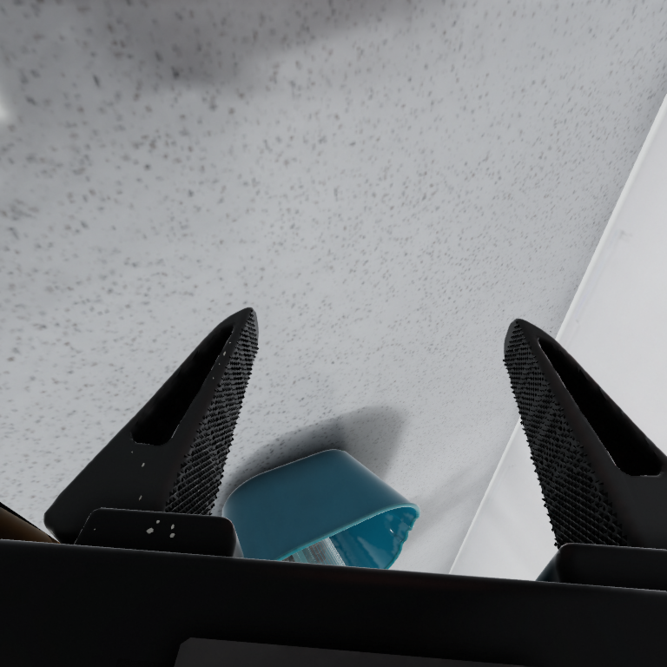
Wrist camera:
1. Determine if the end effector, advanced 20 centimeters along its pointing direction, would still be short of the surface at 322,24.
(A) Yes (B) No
(B)
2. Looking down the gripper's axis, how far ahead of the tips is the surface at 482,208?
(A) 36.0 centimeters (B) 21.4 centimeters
(B)
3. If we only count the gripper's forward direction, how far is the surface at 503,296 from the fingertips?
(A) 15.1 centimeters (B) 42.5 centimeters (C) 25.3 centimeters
(C)
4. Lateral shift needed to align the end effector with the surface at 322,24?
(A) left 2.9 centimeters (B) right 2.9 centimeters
(A)
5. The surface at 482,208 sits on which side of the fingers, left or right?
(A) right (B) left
(A)
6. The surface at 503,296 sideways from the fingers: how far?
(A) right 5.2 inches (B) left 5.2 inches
(A)
